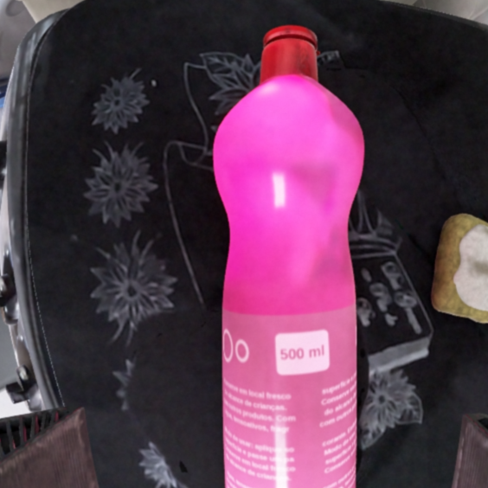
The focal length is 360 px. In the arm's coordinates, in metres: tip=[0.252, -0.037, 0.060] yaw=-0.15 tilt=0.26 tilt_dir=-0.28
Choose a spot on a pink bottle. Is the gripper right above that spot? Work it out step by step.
Pink bottle: at (287, 457)
Spot straight below the gripper: (266, 385)
Offset right in the image ≈ 0.007 m
Offset up in the image ≈ -0.031 m
Image right, in the arm's axes = (cos(yaw), sin(yaw)) = (cos(-0.15), sin(-0.15)) = (0.989, -0.149)
Image up, in the arm's axes = (-sin(yaw), cos(yaw)) = (0.149, 0.989)
Move = offset right × image right + offset up × image up = 0.007 × (0.989, -0.149) + (-0.031) × (0.149, 0.989) = (0.002, -0.032) m
New position = tip + move = (0.252, -0.037) + (0.002, -0.032) = (0.254, -0.069) m
Distance to move = √(0.002² + (-0.032)²) = 0.032 m
Lined up (within 0.02 m)? 0.032 ≥ 0.02, so no
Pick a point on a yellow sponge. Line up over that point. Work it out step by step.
Yellow sponge: at (472, 288)
Spot straight below the gripper: (266, 385)
Offset right in the image ≈ 0.134 m
Offset up in the image ≈ 0.028 m
Image right, in the arm's axes = (cos(yaw), sin(yaw)) = (cos(-0.15), sin(-0.15)) = (0.989, -0.149)
Image up, in the arm's axes = (-sin(yaw), cos(yaw)) = (0.149, 0.989)
Move = offset right × image right + offset up × image up = 0.134 × (0.989, -0.149) + 0.028 × (0.149, 0.989) = (0.137, 0.008) m
New position = tip + move = (0.252, -0.037) + (0.137, 0.008) = (0.389, -0.029) m
Distance to move = √(0.137² + 0.008²) = 0.137 m
Already lined up (within 0.02 m)? 0.137 ≥ 0.02, so no
